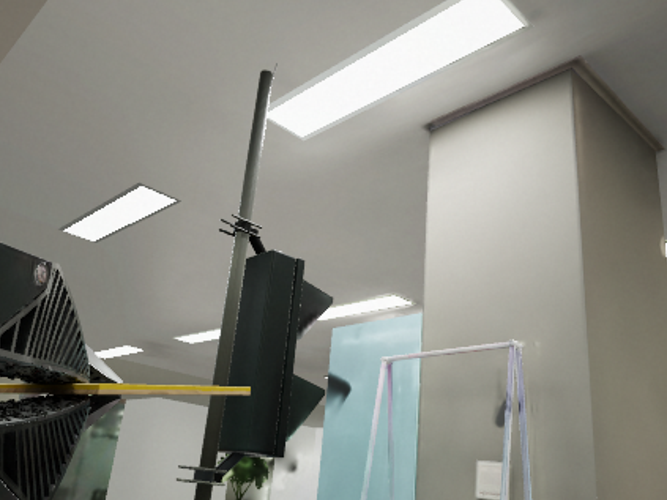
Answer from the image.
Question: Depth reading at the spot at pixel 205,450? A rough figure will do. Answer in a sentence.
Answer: I'd estimate 199cm.

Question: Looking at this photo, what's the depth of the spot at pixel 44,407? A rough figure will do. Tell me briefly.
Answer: Roughly 17cm from the viewpoint.

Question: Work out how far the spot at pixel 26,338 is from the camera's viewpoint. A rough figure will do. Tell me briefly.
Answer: Roughly 14cm.

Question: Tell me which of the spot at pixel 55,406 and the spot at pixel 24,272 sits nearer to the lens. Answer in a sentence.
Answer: It looks like the spot at pixel 24,272 is nearer.

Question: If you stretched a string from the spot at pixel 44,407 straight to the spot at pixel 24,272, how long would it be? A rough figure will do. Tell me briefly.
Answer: About 4cm apart.

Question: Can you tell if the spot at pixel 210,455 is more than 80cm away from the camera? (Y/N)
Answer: Y

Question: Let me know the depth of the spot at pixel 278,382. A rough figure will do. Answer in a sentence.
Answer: It's 213cm away.

